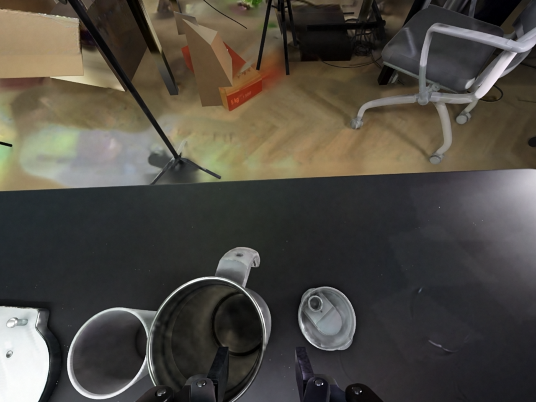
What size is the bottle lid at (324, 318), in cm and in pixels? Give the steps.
Real size ≈ 8.7 cm
Edge pixels: (298, 318), (355, 318)
Apparent size = 355 - 298 = 57 px
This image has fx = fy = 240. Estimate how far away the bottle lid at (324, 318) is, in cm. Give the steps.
Distance from the camera = focal length × real size / apparent size = 240 × 8.7 / 57 = 36.6 cm
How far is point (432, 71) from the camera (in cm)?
102.6
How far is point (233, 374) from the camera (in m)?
0.251
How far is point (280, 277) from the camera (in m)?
0.409
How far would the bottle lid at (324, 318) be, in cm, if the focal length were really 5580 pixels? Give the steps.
Distance from the camera = focal length × real size / apparent size = 5580 × 8.7 / 57 = 851.7 cm
